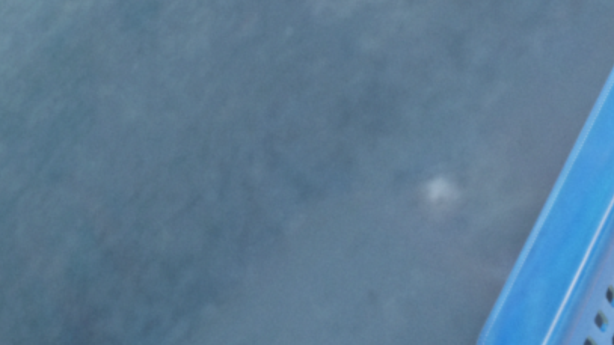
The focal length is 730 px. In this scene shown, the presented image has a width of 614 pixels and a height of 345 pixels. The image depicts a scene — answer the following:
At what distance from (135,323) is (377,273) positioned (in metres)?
0.134

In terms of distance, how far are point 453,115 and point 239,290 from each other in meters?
0.134

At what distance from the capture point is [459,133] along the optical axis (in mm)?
344

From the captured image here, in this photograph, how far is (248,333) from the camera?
34.7 centimetres

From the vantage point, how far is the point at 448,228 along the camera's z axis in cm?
32.4

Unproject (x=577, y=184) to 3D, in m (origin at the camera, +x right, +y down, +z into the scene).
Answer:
(0.071, 0.003, 0.192)

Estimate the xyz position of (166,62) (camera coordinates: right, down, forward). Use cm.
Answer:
(-9.0, -7.1, 47.2)

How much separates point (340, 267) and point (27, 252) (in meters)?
0.210

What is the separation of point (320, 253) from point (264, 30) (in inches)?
6.25

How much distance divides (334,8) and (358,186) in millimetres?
123

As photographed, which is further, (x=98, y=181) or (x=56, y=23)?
(x=56, y=23)

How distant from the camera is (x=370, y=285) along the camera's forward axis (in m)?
0.329

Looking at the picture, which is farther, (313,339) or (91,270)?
(91,270)

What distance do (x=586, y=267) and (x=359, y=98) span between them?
8.40 inches

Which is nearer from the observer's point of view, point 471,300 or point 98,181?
point 471,300

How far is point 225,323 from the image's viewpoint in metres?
0.356

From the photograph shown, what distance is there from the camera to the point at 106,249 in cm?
41.7

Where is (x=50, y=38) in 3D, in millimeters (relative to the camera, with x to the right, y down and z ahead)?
(-190, -100, 549)

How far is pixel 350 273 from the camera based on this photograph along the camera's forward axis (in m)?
0.336

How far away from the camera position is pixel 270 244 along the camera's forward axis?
0.365m

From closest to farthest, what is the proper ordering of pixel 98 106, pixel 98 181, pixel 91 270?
pixel 91 270 → pixel 98 181 → pixel 98 106

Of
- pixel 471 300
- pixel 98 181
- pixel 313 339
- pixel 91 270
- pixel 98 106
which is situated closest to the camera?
pixel 471 300

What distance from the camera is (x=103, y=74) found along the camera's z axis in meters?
0.497
